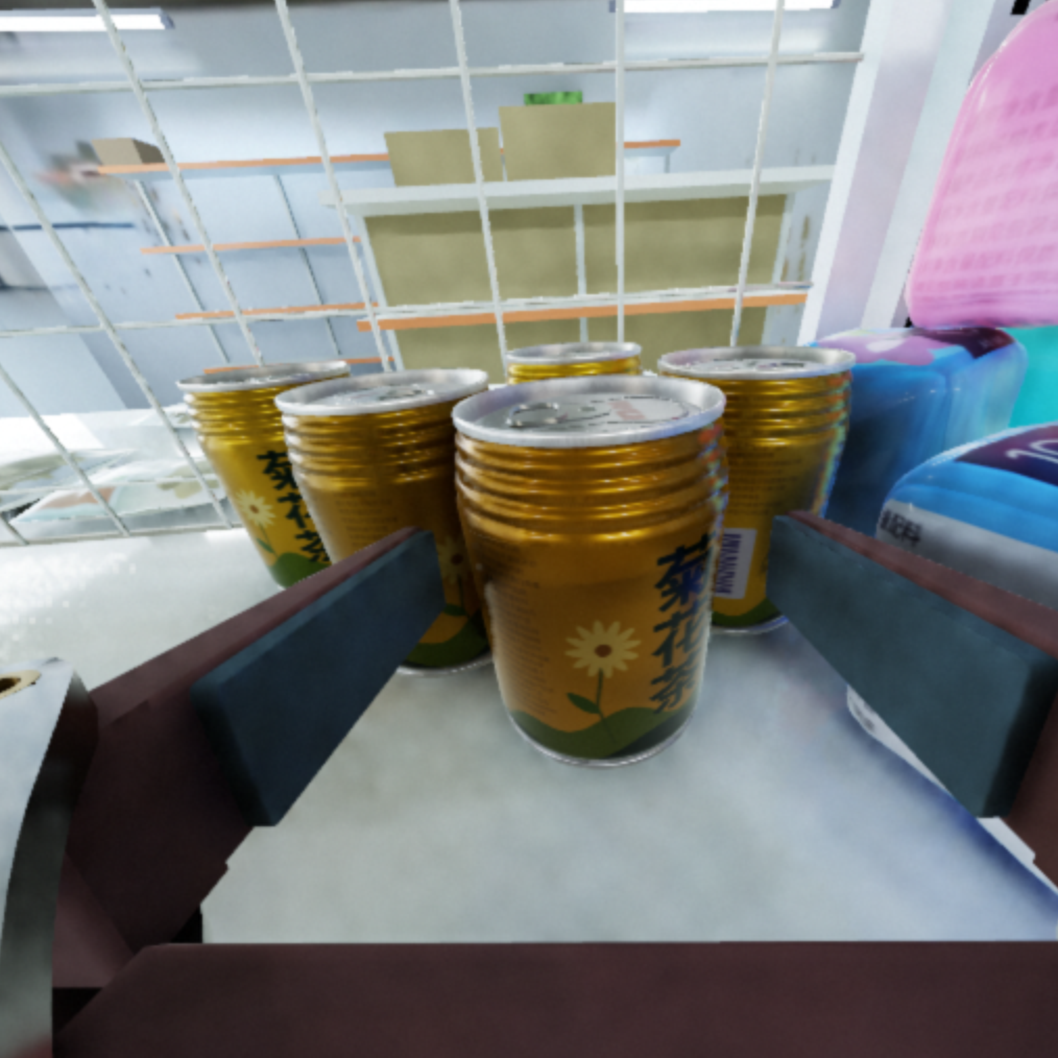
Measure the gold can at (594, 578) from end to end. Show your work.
Real size ≈ 10.6 cm
Opposite edges: (588, 375), (601, 769)
Apparent size = √((601 − 588)² + (769 − 375)²) = 394 px
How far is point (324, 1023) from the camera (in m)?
0.02
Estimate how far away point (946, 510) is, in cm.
7.9
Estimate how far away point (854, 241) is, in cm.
19.4
